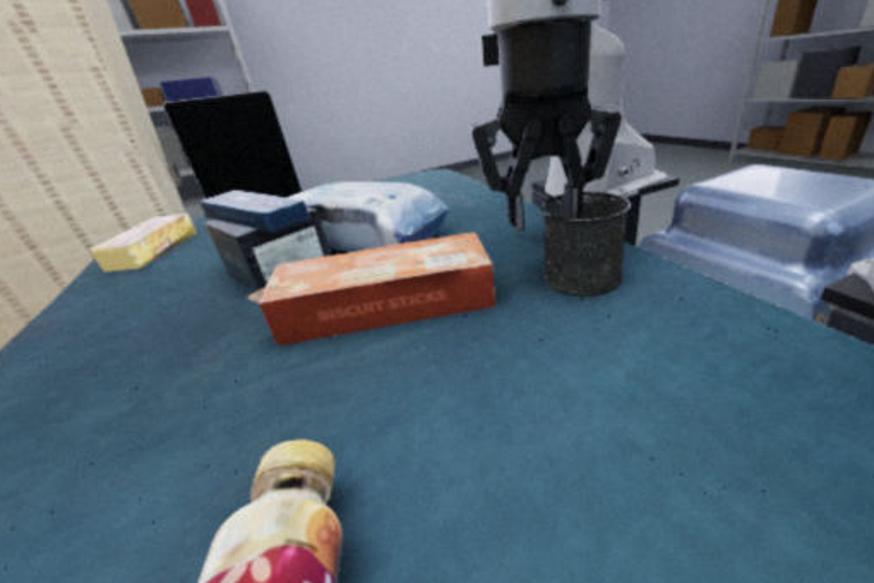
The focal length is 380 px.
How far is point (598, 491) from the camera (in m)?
0.219
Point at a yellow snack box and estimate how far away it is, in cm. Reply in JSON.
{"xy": [115, 258], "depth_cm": 57.8}
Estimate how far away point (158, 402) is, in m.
0.321
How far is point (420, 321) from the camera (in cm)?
38.7
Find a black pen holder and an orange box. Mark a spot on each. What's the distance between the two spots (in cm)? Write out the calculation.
Black pen holder: pixel (578, 275), depth ≈ 38.7 cm
Orange box: pixel (446, 270), depth ≈ 36.9 cm
Difference in the image plane ≈ 13.2 cm
Depth difference = 38.7 − 36.9 = 1.8 cm
Total distance = √(difference in the image plane² + depth difference²) = √(13.2² + 1.8²) = 13.3 cm
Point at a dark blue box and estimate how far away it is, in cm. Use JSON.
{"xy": [225, 204], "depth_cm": 46.8}
